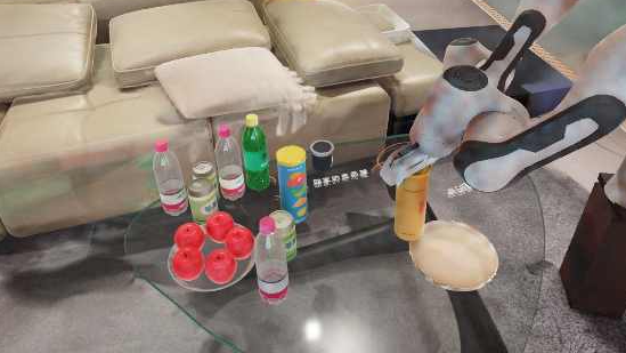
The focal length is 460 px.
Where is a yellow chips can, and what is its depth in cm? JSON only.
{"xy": [406, 202], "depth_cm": 99.6}
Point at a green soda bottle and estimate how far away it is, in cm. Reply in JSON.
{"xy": [259, 161], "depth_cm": 122.5}
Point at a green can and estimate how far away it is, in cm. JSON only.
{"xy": [198, 187], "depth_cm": 113.9}
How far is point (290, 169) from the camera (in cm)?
108.0
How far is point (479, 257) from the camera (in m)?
1.069
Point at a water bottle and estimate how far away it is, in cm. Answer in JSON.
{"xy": [275, 266], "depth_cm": 91.1}
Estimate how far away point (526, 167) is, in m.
0.692
